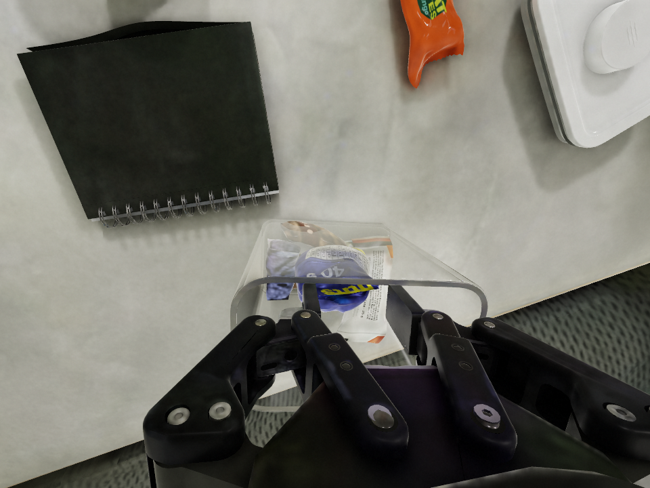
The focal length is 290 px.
Gripper needs to go left or right to reach the black notebook seen at (210, 142)? Tell me briefly.

Left for the black notebook seen at (210, 142).

Where is the orange packet seen at (434, 39) relative to my fingertips, in my own frame? Reply in plain English.

Approximately 82 mm to the right, 174 mm up and 109 mm forward.

Homework: in the wrist camera image, how far above or below the gripper axis is the spot at (206, 43)? Tell me briefly.

About 168 mm up.

Which direction and how far sideways to align the fingertips with the spot at (206, 43)? Tell me briefly.

Should be 100 mm to the left.

What is the full left/right, up/down, forward/back move of the jaws toward the spot at (319, 85)? Reply in plain English.

To get to the spot at (319, 85): 9 mm to the left, 146 mm up and 135 mm forward.

Teleop check — nudging the hand 200 mm forward, would it still be short of the black notebook seen at (210, 142)?

no

By how much should the gripper move forward to bring its tips level with the spot at (206, 43)? Tell me briefly.

Close to 105 mm.

